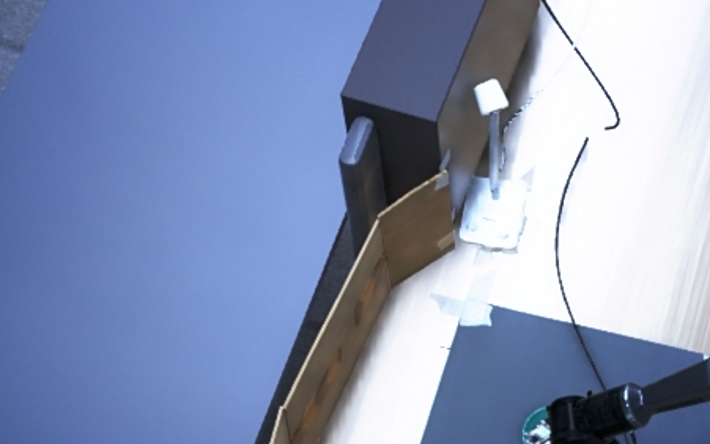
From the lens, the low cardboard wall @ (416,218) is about 3.00m away.
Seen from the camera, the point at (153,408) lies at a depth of 3.06m.
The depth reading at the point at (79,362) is 3.11m.
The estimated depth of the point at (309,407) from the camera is 2.91m.
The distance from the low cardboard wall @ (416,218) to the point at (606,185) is 0.34m.
